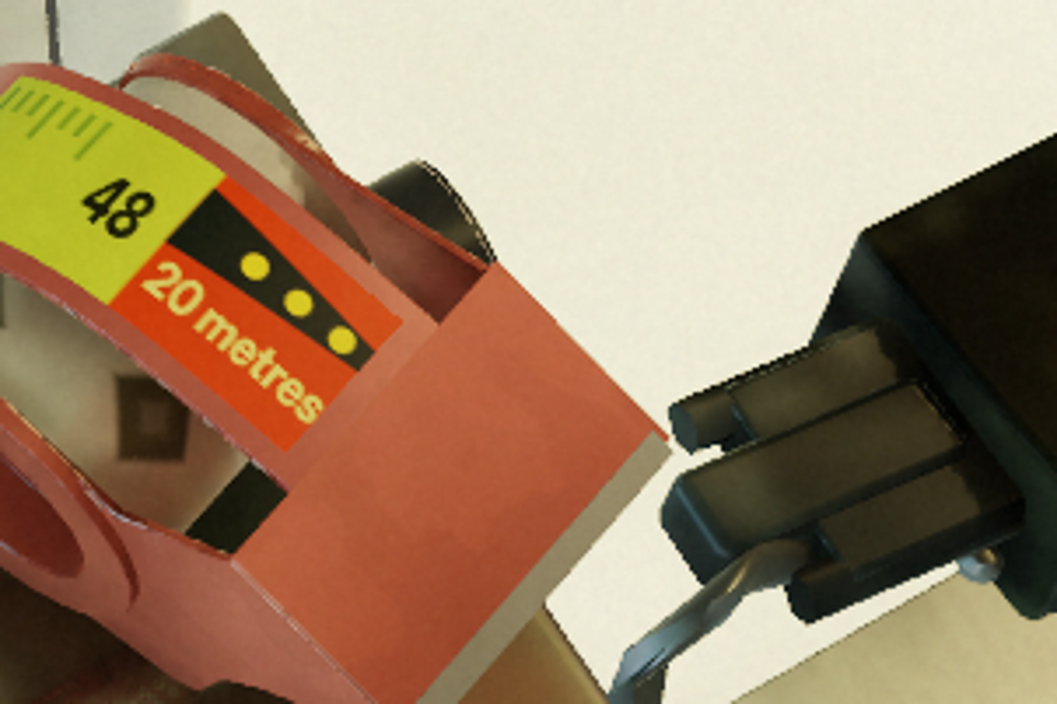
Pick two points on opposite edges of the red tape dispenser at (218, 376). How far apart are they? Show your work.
True size ≈ 7.0 cm
Edge pixels: (35, 589), (377, 194)
Apparent size = √((377 − 35)² + (589 − 194)²) = 522 px
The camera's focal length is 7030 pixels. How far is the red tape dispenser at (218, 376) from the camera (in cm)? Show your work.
Depth = focal length × true size / apparent size = 7030 × 7.0 / 522 = 94.3 cm
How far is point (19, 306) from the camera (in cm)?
89.4
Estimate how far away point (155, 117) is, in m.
0.891
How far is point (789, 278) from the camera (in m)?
1.224
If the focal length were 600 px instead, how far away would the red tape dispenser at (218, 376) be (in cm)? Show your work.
Depth = focal length × true size / apparent size = 600 × 7.0 / 522 = 8.0 cm
